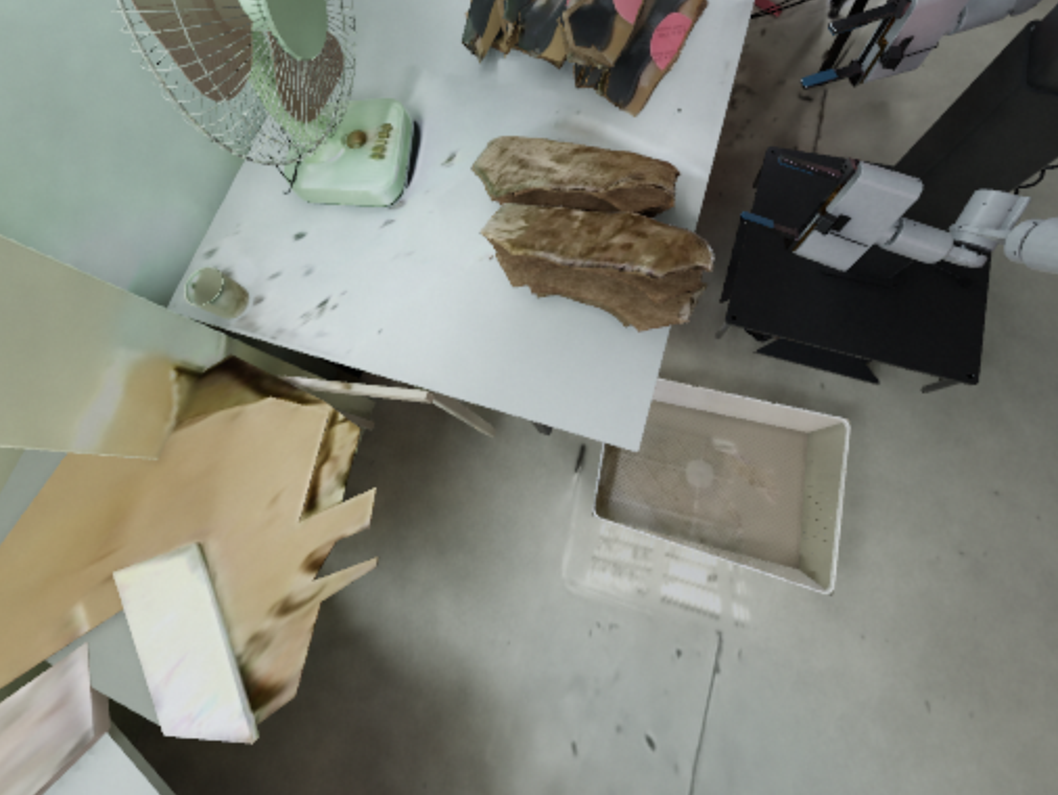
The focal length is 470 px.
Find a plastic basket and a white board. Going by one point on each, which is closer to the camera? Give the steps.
Plastic basket: pixel (739, 471), depth ≈ 139.1 cm
White board: pixel (182, 618), depth ≈ 76.5 cm
Comparison: 76.5 < 139.1
Closer: white board
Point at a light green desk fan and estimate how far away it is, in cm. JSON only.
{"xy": [293, 13], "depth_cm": 65.0}
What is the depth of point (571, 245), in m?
0.755
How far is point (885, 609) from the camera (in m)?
1.242
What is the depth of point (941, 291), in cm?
118.1
